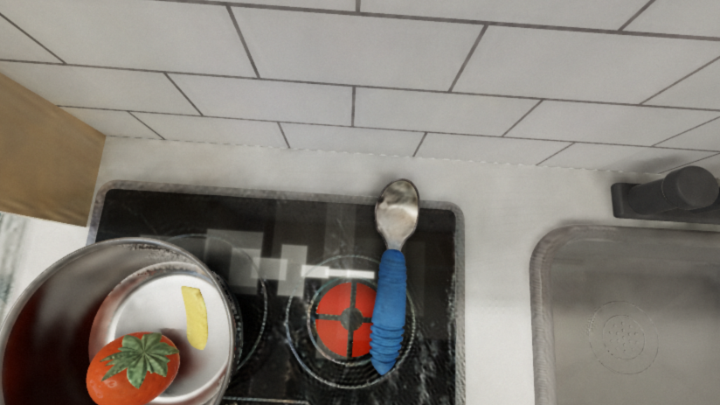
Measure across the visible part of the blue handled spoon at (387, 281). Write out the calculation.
Real size ≈ 13.2 cm
Edge pixels: (376, 369), (401, 178)
Apparent size = √((401 − 376)² + (369 − 178)²) = 193 px
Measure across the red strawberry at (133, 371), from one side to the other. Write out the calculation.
Real size ≈ 4.0 cm
Edge pixels: (106, 344), (158, 396)
Apparent size = √((158 − 106)² + (396 − 344)²) = 74 px
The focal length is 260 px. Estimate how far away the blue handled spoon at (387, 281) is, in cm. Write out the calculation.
Depth = focal length × real size ÷ apparent size = 260 × 13.2 ÷ 193 = 17.8 cm
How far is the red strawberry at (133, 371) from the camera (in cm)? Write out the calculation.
Depth = focal length × real size ÷ apparent size = 260 × 4.0 ÷ 74 = 14.1 cm
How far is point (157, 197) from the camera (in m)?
0.194
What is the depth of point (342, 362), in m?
0.179
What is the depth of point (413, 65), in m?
0.119
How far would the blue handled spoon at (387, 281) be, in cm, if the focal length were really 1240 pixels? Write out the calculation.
Depth = focal length × real size ÷ apparent size = 1240 × 13.2 ÷ 193 = 84.8 cm
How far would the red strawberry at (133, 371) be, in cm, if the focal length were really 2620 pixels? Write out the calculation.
Depth = focal length × real size ÷ apparent size = 2620 × 4.0 ÷ 74 = 141.6 cm
